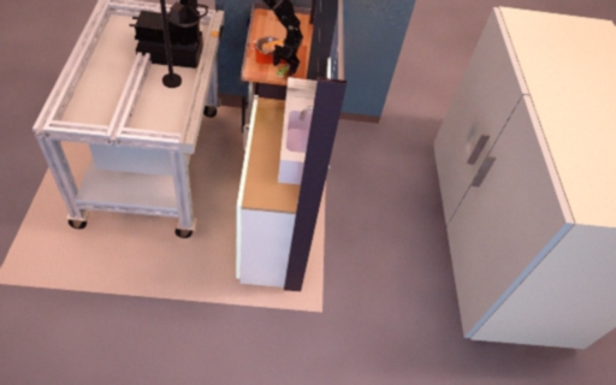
What depth would a depth sensor at the camera report for the surface at column 564, row 185? Measure in m. Tell me briefly.
Answer:
About 1.2 m.
From this vantage point, how far off is the surface at column 329, row 237? Measure in m. Answer in a sentence.
Answer:
It's about 1.9 m away.
What's the range from the camera to the surface at column 416, row 77? Measure in m. Tell me briefly.
Answer:
About 2.5 m.
